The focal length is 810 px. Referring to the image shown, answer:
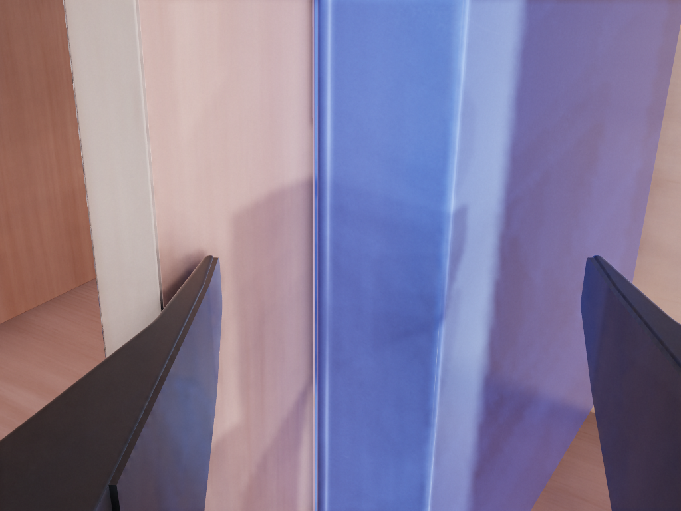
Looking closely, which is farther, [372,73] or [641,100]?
[641,100]

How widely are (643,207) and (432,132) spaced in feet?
0.799

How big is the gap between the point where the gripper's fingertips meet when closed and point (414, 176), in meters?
0.027

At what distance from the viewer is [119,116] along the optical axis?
0.485ft

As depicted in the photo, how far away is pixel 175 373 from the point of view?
0.423ft

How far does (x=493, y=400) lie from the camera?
24.6 centimetres

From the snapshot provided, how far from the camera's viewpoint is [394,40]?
17.2 cm

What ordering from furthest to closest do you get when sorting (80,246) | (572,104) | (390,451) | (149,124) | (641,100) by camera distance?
(80,246)
(641,100)
(572,104)
(390,451)
(149,124)

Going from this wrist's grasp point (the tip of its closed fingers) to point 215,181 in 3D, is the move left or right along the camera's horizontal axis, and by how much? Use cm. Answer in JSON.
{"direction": "left", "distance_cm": 3.9}

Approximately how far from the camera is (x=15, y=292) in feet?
2.063

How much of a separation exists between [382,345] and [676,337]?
84mm

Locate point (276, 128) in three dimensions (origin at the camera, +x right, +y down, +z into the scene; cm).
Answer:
(-1.4, -2.8, 18.0)

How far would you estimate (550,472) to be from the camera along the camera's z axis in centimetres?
34.7

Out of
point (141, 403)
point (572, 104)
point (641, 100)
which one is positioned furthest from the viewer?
point (641, 100)

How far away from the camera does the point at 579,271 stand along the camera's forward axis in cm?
30.3

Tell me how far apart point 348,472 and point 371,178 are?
88mm

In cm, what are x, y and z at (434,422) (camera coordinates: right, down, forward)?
(2.4, 4.3, 20.6)

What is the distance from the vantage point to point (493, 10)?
0.174 meters

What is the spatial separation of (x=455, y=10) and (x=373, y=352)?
0.087 metres

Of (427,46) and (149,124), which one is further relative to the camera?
(427,46)

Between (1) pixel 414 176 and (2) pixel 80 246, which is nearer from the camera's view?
(1) pixel 414 176

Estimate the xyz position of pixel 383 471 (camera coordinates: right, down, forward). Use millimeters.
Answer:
(12, 59, 220)

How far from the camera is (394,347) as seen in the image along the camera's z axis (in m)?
0.202

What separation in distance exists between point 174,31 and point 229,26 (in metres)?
0.016

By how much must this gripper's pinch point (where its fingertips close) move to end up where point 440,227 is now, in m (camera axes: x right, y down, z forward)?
(0.010, -0.012, 0.015)

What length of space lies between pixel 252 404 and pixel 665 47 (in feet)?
0.803

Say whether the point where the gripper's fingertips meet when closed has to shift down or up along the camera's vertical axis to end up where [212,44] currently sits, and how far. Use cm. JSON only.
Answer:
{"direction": "up", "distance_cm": 4.6}
